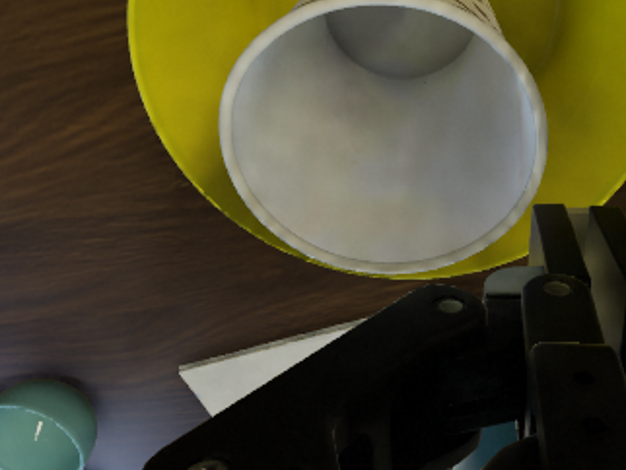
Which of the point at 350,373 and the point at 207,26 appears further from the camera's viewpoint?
the point at 207,26

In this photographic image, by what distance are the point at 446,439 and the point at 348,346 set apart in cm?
2.8

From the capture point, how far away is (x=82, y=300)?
1.346ft

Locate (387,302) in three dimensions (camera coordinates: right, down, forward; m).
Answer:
(0.040, 0.034, 0.385)

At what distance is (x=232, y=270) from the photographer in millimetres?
385

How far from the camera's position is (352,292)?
1.258 feet

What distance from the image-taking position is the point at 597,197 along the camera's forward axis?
25.3 cm

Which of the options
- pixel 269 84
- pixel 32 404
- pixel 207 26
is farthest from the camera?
pixel 32 404

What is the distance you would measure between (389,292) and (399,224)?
155mm

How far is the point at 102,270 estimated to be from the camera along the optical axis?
0.396 m

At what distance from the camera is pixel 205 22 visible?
0.263 meters

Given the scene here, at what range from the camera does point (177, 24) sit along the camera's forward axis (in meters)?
0.253

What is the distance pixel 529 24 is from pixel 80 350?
299 mm

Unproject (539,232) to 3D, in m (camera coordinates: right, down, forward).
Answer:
(0.046, 0.000, 0.146)

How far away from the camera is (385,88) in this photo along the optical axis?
11.24 inches

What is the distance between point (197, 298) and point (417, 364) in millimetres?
300

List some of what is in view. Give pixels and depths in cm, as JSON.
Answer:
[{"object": "teal measuring cup", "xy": [51, 451], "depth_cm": 46.1}]
